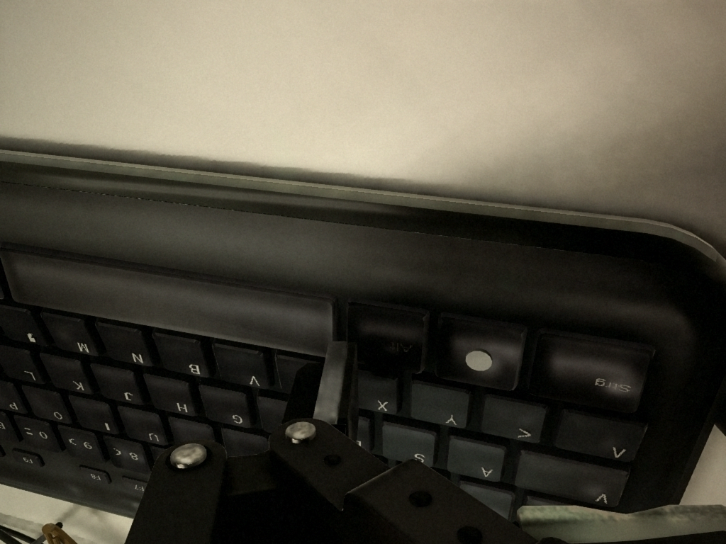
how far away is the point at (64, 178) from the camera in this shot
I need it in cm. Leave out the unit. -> 16.4
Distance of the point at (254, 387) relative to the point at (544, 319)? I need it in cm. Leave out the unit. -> 8.9
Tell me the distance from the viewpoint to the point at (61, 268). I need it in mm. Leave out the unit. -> 175
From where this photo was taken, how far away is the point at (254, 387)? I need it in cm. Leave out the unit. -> 18.5
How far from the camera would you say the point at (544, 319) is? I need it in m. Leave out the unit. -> 0.142
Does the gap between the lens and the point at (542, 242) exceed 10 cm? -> yes
